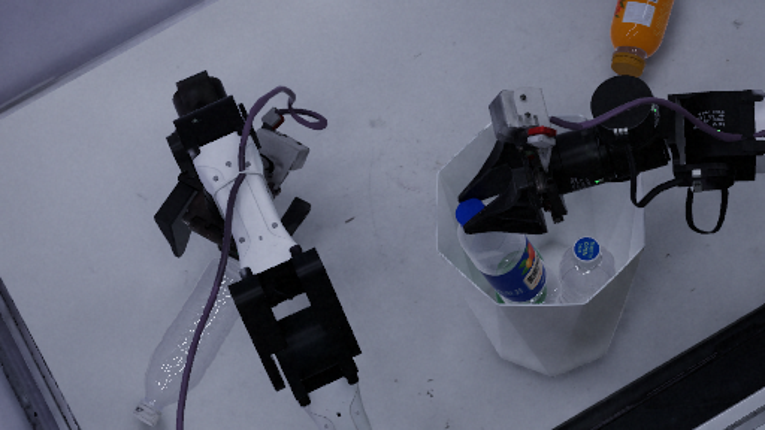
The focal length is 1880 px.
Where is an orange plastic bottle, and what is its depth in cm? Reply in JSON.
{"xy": [634, 27], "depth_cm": 222.7}
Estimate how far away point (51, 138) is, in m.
2.337
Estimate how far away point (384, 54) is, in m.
2.325
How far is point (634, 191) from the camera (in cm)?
169.7
